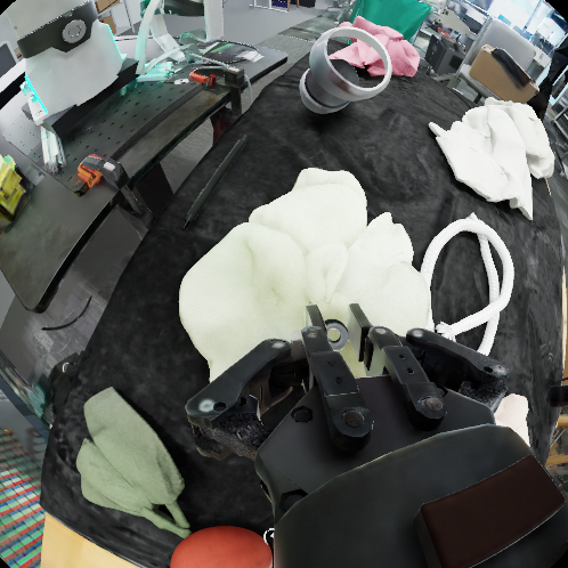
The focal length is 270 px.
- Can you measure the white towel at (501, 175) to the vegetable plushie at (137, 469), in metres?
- 0.551 m
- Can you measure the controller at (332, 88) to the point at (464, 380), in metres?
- 0.280 m
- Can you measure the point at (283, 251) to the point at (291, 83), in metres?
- 0.329 m
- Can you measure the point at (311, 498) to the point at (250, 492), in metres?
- 0.198 m
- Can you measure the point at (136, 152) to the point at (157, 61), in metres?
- 0.169 m
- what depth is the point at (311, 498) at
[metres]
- 0.040 m
